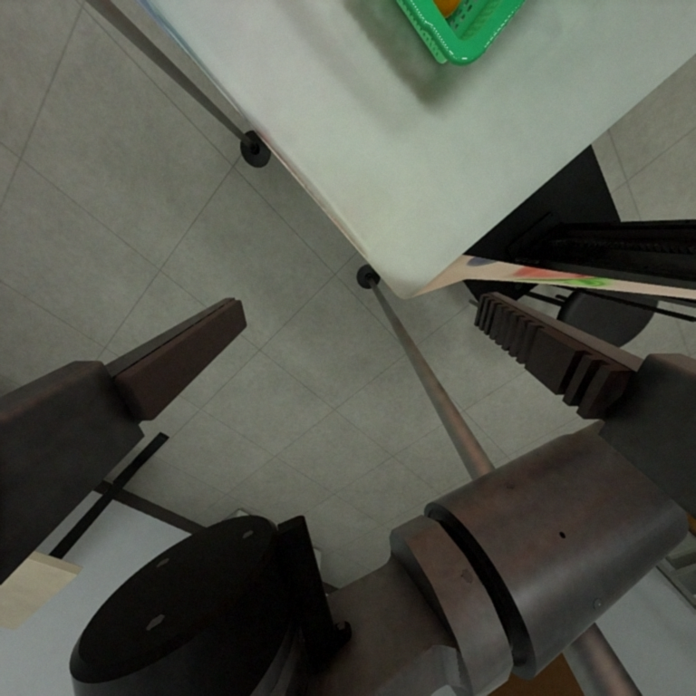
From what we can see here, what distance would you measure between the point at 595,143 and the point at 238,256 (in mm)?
1604

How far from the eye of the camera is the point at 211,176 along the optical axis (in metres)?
1.02

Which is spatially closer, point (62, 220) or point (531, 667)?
point (531, 667)

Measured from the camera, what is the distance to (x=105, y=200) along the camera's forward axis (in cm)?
105.2

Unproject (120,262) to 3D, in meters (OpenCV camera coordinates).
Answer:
(-1.083, -0.409, 1.160)

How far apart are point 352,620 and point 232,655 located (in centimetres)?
6.1

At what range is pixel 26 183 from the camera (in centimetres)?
101.9

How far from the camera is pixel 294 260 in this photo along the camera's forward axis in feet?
3.85

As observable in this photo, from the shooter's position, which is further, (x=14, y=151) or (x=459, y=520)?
(x=14, y=151)

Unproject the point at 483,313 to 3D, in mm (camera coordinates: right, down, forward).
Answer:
(50, -13, 89)

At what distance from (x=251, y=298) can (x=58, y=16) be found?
42.51 inches

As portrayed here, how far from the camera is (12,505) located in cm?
3.3

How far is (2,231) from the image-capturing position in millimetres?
1094

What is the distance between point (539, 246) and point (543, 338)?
100.2cm

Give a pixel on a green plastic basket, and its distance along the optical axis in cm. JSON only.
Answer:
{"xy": [426, 24], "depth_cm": 27.6}

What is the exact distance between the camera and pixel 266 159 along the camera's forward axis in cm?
99.4

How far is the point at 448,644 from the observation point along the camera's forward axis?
90 millimetres
